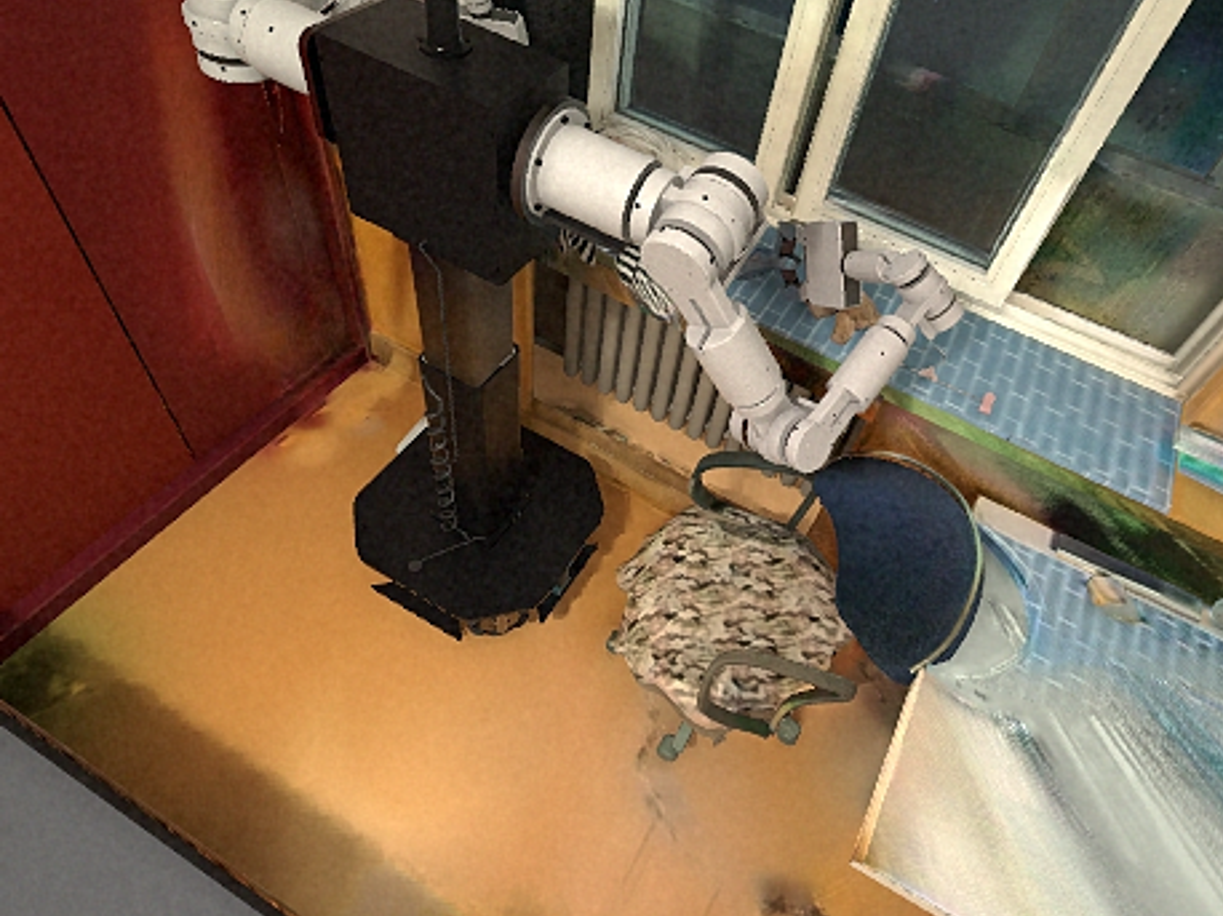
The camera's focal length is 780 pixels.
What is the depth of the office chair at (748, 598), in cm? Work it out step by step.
Physical span ≈ 73.9 cm
Edges: (622, 615), (982, 567)
Span in the image = √((982 - 622)² + (615 - 567)²) = 363 px
Distance from the camera = focal length · physical span / span in the image = 780 · 73.9 / 363 = 158.8 cm
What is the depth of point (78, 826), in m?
1.13
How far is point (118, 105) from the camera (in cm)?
145.4
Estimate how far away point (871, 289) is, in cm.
174.9
